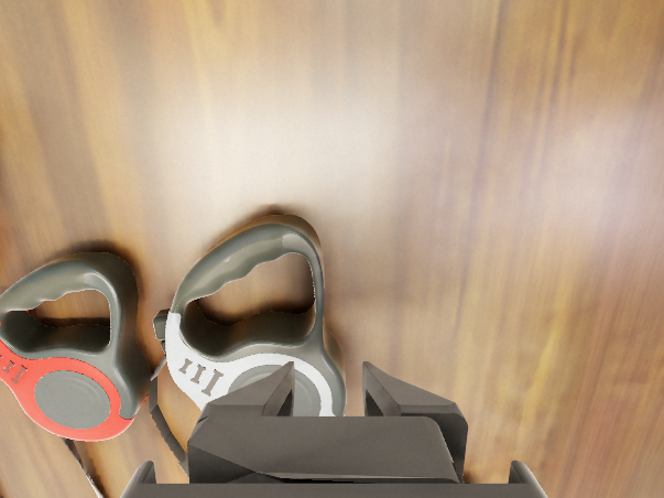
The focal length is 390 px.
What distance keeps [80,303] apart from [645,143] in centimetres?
35.1

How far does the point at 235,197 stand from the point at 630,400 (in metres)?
0.31

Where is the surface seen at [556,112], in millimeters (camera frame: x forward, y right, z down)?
(211, 121, -73)

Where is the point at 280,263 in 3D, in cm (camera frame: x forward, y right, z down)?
(24.1, -3.2, 0.9)

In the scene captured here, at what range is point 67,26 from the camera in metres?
0.19

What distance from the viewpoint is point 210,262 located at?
20.3 cm

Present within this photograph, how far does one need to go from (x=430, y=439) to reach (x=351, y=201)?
0.15m

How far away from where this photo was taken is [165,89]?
204 millimetres

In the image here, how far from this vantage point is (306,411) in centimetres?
23.3

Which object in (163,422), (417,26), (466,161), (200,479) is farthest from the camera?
(163,422)

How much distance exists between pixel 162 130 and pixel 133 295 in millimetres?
100

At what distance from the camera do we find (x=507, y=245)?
239mm

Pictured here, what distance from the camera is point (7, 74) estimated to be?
200mm

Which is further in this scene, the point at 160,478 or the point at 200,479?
the point at 160,478

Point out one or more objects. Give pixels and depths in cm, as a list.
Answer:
- grey retractable leash [192, 356]: 22.1 cm
- red retractable leash [33, 360]: 22.7 cm

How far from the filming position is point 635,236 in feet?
0.78

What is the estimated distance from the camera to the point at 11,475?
1.000ft

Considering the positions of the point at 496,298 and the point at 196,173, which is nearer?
the point at 196,173
